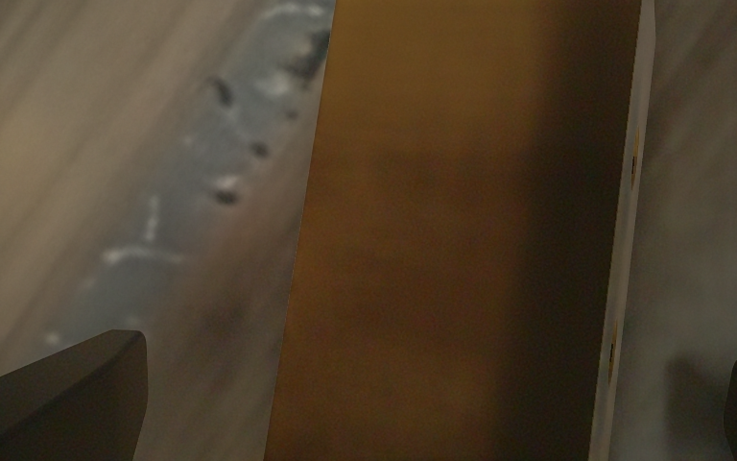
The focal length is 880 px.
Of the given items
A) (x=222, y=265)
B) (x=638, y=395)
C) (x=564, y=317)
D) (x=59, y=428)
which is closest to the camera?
(x=59, y=428)

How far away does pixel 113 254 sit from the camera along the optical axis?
0.568 feet

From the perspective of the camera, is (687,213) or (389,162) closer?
(389,162)

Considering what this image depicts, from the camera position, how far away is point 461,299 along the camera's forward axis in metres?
0.107

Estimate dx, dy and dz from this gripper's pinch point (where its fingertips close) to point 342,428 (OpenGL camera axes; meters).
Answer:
(-0.012, -0.005, 0.001)

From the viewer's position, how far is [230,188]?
6.55 inches

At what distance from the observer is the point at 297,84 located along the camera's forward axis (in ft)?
0.542

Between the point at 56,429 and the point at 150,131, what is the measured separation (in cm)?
10.2

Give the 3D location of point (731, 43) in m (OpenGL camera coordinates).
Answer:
(0.058, 0.030, -0.140)

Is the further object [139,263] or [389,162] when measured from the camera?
[139,263]

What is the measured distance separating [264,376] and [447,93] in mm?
70

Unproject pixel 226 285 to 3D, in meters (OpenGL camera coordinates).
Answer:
(-0.026, -0.010, -0.164)

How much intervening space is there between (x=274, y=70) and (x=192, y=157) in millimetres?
23

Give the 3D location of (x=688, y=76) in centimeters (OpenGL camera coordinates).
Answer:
(5.1, 2.5, -14.1)

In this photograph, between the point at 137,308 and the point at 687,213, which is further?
the point at 137,308

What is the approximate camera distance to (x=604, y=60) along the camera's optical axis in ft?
0.348

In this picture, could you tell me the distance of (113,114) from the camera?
0.585 ft

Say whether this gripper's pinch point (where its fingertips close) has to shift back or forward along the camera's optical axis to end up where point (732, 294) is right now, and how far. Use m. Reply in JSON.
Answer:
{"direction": "forward", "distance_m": 0.024}

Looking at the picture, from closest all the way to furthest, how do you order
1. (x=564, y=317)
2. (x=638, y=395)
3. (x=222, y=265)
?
(x=564, y=317) < (x=638, y=395) < (x=222, y=265)

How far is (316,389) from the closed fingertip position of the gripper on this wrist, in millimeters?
15

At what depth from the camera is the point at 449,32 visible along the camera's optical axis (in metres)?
0.113

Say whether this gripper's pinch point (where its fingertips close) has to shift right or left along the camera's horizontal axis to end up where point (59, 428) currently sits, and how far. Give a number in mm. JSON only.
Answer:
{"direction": "left", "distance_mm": 37}

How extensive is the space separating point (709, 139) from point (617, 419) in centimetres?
4.6

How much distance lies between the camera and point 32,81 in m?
0.187

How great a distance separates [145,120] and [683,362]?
11.0cm

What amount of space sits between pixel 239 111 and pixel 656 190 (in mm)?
78

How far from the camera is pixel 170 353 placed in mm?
165
